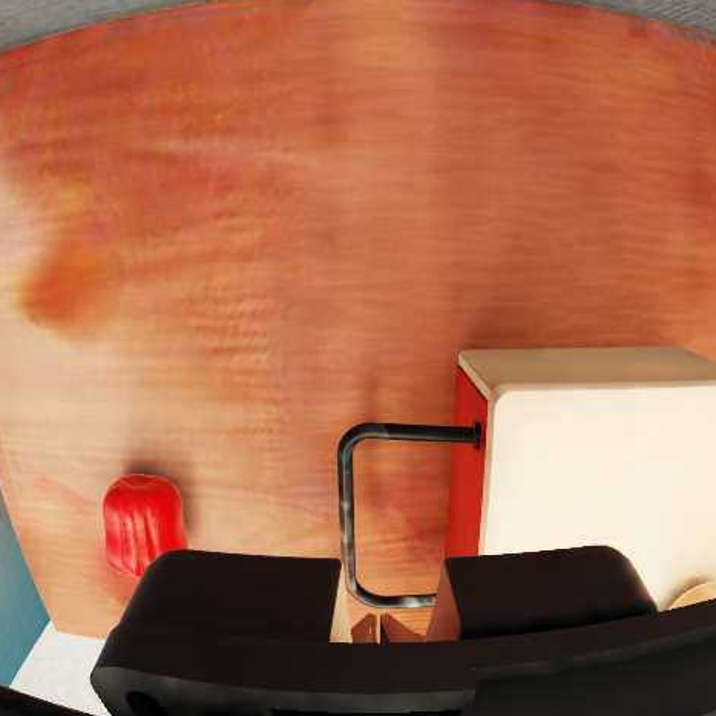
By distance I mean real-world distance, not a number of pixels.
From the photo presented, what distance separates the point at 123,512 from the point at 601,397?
0.227 meters

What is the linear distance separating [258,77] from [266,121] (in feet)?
0.077

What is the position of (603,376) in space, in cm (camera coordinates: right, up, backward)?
(10.8, -0.9, -20.7)

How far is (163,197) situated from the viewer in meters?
0.231

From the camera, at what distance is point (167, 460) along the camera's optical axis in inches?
10.55

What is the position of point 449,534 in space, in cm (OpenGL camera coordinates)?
(5.1, -9.9, -27.2)

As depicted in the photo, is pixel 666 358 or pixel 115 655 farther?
pixel 666 358

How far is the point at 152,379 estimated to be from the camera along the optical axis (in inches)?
10.06

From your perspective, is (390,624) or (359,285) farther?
(359,285)

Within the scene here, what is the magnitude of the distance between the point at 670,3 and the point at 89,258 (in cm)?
33.9

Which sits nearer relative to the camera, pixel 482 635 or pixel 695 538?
pixel 482 635

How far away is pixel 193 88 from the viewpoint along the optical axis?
0.713ft

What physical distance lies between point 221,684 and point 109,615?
0.353m

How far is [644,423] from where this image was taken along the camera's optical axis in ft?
0.528

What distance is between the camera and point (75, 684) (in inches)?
53.12

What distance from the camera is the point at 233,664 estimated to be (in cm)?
3.3

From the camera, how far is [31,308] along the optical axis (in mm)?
243
